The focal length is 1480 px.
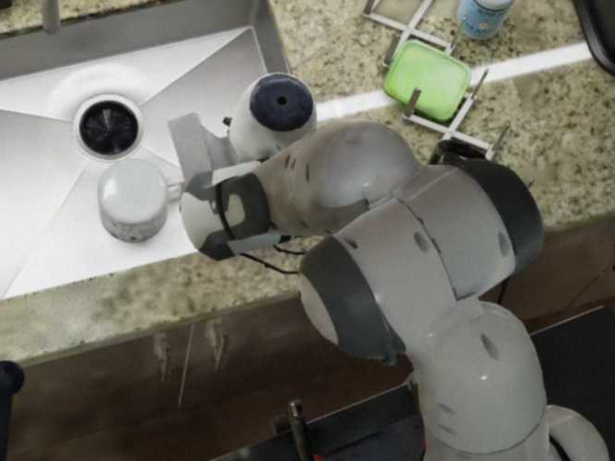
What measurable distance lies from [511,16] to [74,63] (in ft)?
2.175

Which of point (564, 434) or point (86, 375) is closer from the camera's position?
point (564, 434)

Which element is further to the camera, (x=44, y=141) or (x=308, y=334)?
(x=308, y=334)

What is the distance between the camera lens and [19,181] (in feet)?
7.164

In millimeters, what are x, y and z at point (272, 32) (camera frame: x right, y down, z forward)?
(-52, -293, 2183)

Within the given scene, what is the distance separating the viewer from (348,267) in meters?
1.216

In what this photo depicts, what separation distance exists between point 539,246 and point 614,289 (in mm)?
1618

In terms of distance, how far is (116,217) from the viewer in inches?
82.42

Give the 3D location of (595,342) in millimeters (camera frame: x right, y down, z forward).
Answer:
(372, 145, 1928)

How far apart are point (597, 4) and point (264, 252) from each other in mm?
615

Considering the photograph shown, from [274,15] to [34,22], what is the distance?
1.137 feet

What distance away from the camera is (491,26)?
6.973 feet

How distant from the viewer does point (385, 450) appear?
6.024 ft

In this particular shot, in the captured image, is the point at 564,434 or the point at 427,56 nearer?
the point at 564,434

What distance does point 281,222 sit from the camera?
56.13 inches

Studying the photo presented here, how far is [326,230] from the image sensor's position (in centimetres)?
137.2

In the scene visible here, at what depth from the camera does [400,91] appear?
6.944ft
